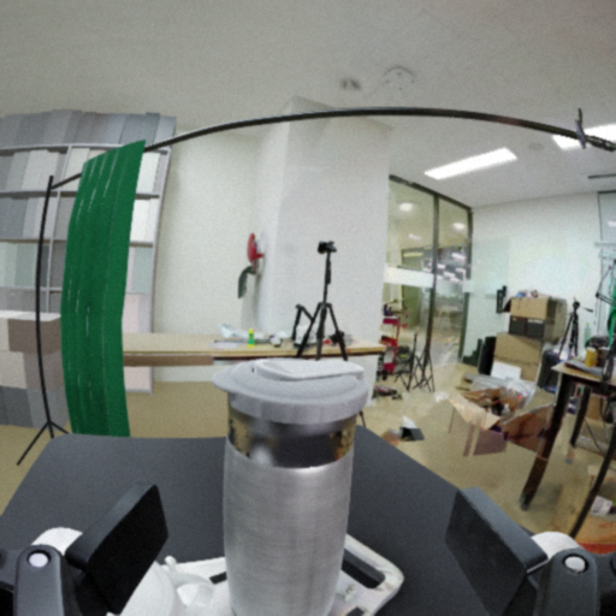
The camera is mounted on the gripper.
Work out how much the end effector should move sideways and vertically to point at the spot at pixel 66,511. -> Depth aside, aligning with the spot at pixel 66,511 needs a move of 12.5 in left and 8.0 in down.
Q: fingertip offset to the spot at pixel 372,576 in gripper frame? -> The arm brings its fingertips to the spot at pixel 372,576 by translating the gripper 2.8 in right, 9.1 in down and 6.1 in forward.
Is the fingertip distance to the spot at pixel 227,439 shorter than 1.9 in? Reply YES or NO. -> NO.
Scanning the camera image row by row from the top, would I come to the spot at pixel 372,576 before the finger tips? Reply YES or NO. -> NO.
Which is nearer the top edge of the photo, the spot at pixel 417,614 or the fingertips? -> The fingertips are nearer the top of the photo than the spot at pixel 417,614.
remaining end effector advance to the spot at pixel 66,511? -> The fingertips would draw even with the spot at pixel 66,511 after a forward move of 6.3 in.
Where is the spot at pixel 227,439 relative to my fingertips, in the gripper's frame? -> The TCP reaches the spot at pixel 227,439 after a tool-frame translation of 1.8 in left, 0.6 in down and 3.2 in forward.
